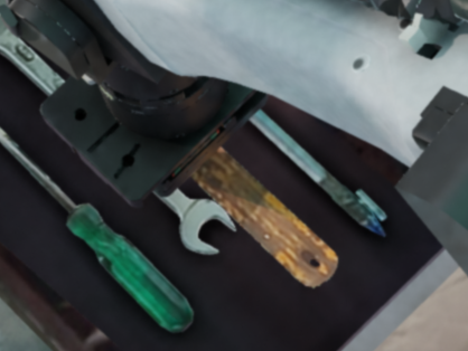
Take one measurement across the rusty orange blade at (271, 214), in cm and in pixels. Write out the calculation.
True span ≈ 2.2 cm
Endpoints: (252, 235), (282, 203)
Apparent span = sqrt((282 - 252)^2 + (235 - 203)^2) = 44 px
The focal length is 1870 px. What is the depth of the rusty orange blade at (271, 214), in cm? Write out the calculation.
Depth = focal length * true span / apparent span = 1870 * 2.2 / 44 = 93.5 cm
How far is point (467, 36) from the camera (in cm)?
51.0
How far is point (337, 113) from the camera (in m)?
0.57
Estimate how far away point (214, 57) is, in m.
0.62
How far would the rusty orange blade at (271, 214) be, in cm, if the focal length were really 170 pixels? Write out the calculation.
Depth = focal length * true span / apparent span = 170 * 2.2 / 44 = 8.5 cm
